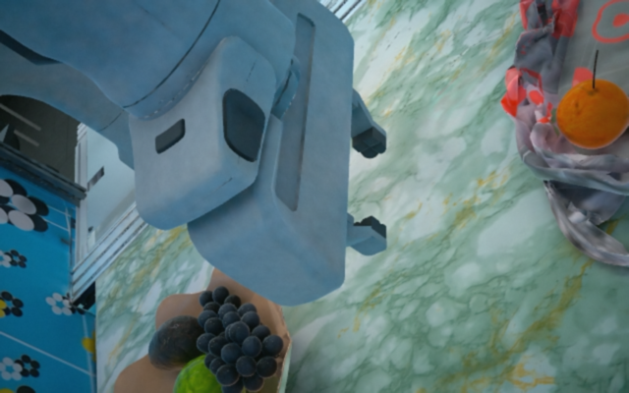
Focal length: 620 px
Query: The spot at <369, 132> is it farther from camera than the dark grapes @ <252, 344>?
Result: no
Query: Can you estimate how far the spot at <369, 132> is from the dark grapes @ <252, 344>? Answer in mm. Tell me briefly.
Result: Approximately 241mm.
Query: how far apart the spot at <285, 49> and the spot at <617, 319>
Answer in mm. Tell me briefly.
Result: Straight line: 293mm.
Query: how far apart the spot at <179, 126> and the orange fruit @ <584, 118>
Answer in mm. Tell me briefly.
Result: Roughly 322mm in a straight line.
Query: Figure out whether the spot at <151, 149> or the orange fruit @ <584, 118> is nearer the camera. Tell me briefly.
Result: It looks like the spot at <151, 149> is nearer.
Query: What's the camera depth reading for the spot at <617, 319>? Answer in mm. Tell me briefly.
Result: 420mm from the camera.
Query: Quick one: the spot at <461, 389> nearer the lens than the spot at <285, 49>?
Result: no
